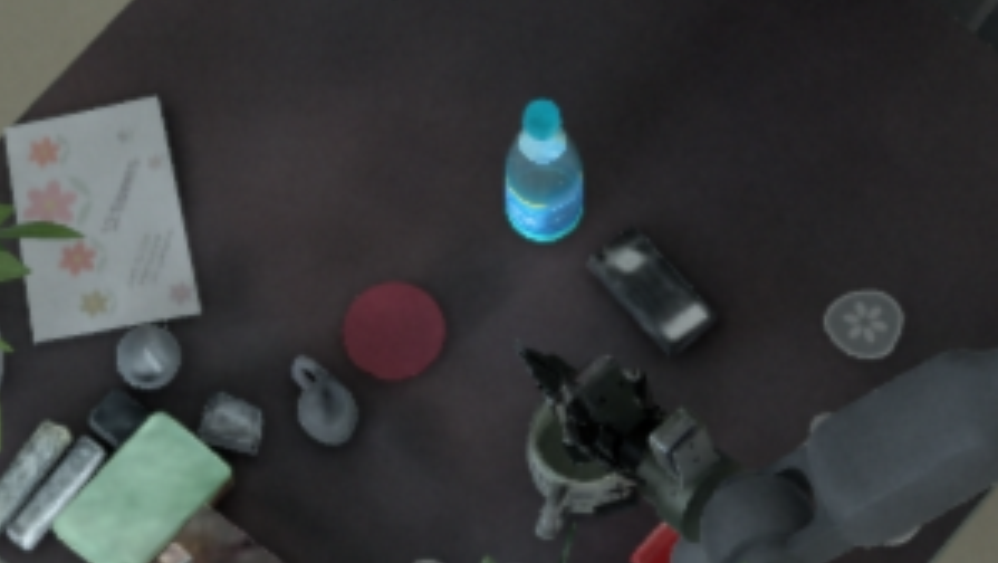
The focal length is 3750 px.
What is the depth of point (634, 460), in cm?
305.2
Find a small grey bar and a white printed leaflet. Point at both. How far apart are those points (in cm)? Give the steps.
Small grey bar: at (28, 527), depth ≈ 325.9 cm
White printed leaflet: at (125, 263), depth ≈ 335.7 cm
Gap across the image ≈ 24.1 cm
Depth gap = 335.7 - 325.9 = 9.8 cm
Straight-line distance = √(gap across the image² + depth gap²) = √(24.1² + 9.8²) = 26.0 cm
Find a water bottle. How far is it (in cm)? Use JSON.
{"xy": [534, 175], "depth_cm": 323.4}
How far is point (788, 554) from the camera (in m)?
2.943
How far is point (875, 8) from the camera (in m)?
3.450
